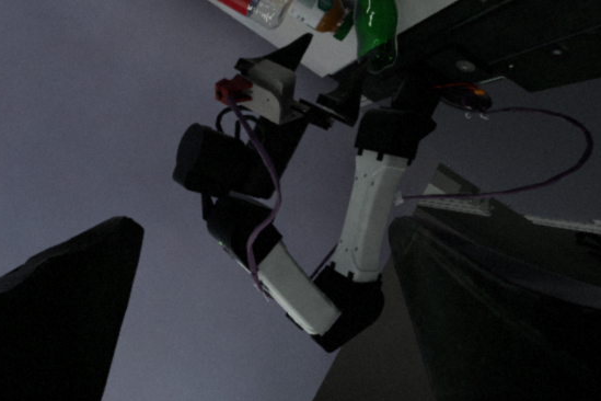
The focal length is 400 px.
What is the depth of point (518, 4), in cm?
41.4
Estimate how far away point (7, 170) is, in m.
0.788
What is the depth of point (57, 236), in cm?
80.8
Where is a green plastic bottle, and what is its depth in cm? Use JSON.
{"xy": [380, 26], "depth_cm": 49.1}
